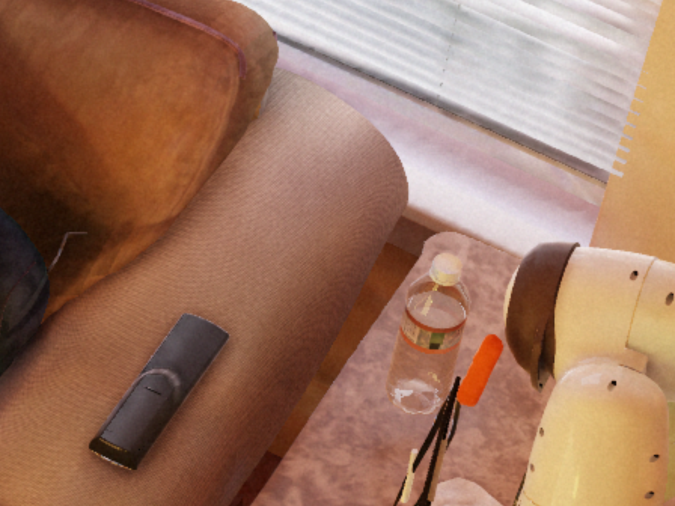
I want to know how far the black remote control at x=180, y=359 is from the spot at pixel x=101, y=23. Give it in m. Just the number.
0.35

From this vantage point, how far off is the clear plastic water bottle at x=416, y=368 (m)? Just the number.
4.53

Now find how far the clear plastic water bottle at x=416, y=368 is from the spot at pixel x=249, y=47. Give it in m. Just the number.
0.36

So is the black remote control at x=180, y=359 further from the camera than 10m, would you say? Write 1 for yes and 0 for no.
0

Give the depth of the spot at pixel x=326, y=365 relative to the camera. Give it in m. Just the number.
5.17

From the camera's viewpoint, is the spot at pixel x=472, y=368 closer in than the spot at pixel x=216, y=97? Write 1 for yes and 0 for no.
1

Camera distance of the spot at pixel x=101, y=23 (m)? Just the number.
4.49

